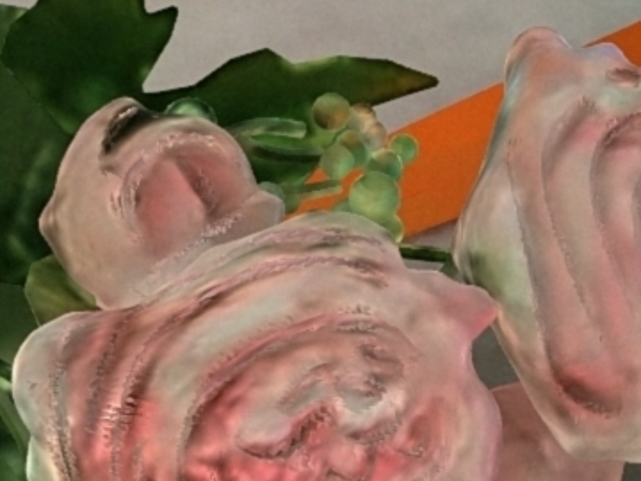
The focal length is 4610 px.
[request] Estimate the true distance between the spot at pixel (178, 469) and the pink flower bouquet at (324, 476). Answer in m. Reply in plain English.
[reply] The direct distance between the spot at pixel (178, 469) and the pink flower bouquet at (324, 476) works out to 0.021 metres.
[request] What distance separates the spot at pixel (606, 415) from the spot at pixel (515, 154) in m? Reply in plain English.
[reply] The spot at pixel (515, 154) lies at a distance from the spot at pixel (606, 415) of about 0.040 metres.
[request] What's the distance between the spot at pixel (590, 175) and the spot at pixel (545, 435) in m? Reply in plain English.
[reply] The actual distance between the spot at pixel (590, 175) and the spot at pixel (545, 435) is close to 0.056 metres.
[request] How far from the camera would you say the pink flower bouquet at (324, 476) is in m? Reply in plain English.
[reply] The pink flower bouquet at (324, 476) sits 0.611 metres from the camera.
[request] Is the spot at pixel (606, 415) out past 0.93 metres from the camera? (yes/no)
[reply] No.
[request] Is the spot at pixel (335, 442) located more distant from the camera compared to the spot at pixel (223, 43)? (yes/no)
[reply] No.
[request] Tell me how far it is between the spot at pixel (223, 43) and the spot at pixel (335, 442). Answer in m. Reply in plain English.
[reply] The 3D distance between the spot at pixel (223, 43) and the spot at pixel (335, 442) comes to 0.234 metres.
